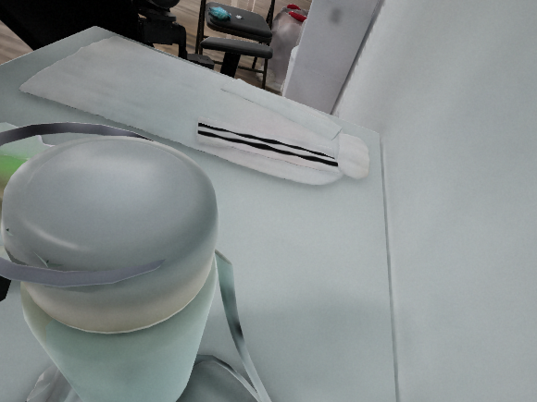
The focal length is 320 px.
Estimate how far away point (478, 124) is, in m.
0.356
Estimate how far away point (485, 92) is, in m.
0.364
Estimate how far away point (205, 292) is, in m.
0.143
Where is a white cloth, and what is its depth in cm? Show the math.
Position in the image: (297, 135)
Opposite edges: (59, 60), (370, 165)
Size in the image = sqrt((370 - 59)**2 + (165 - 60)**2) = 328 px
Actual size ~ 51.1 cm
Distance = focal length * actual size / size in the image = 320 * 51.1 / 328 = 49.9 cm
